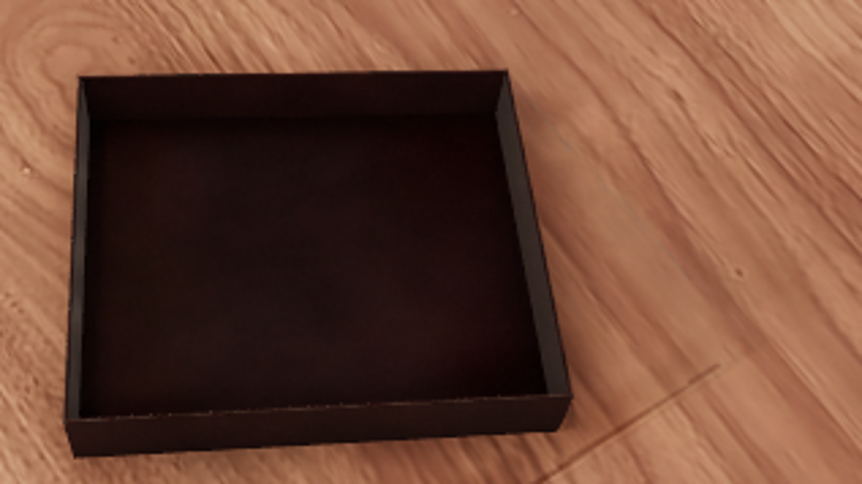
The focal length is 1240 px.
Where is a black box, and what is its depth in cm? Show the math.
Position in the image: (194, 248)
Edges: (70, 268), (543, 242)
Size in the image = √((543 − 70)² + (268 − 242)²) = 474 px
Physical size ≈ 13.7 cm
Depth = focal length × physical size ÷ size in the image = 1240 × 13.7 ÷ 474 = 35.8 cm
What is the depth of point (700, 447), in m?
0.345
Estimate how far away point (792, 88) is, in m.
0.419
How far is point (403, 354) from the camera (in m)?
0.351
